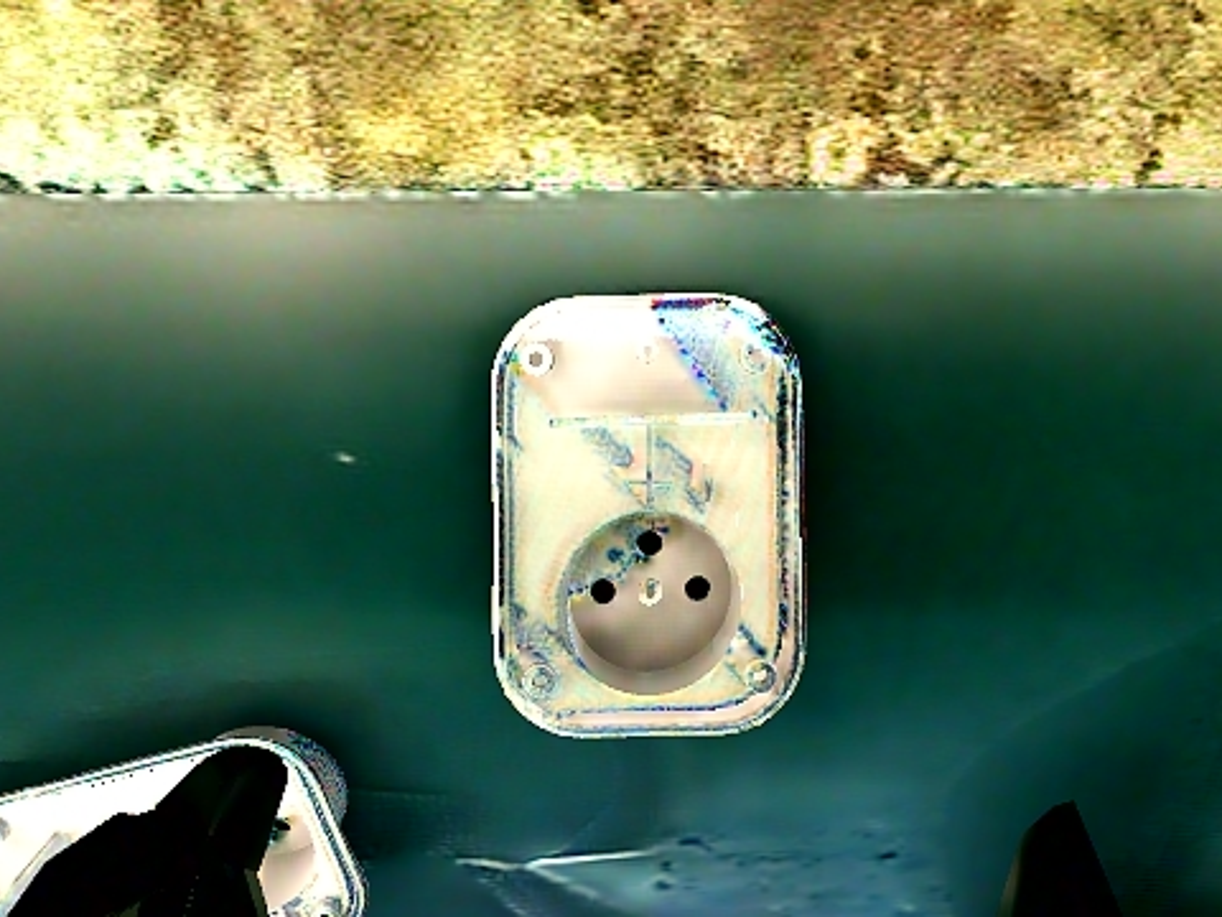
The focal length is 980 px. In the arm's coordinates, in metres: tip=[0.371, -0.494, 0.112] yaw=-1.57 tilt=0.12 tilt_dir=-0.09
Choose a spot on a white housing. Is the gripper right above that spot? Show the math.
White housing: pixel (658, 398)
Where the gripper would land: (637, 528)
Offset right in the picture ~ 0.004 m
Offset up in the picture ~ 0.030 m
Picture right, in the arm's axes = (cos(yaw), sin(yaw)) = (cos(-1.57), sin(-1.57)) = (0.001, -1.000)
Picture up, in the arm's axes = (-sin(yaw), cos(yaw)) = (1.000, 0.001)
Move = offset right * picture right + offset up * picture up = 0.004 * (0.001, -1.000) + 0.030 * (1.000, 0.001) = (0.030, -0.004) m
Target = tip + move = (0.371, -0.494) + (0.030, -0.004) = (0.401, -0.498) m
Distance to move = sqrt(0.030**2 + (-0.004)**2) = 0.030 m
Lined up (within 0.02 m)? 0.030 >= 0.02, so no
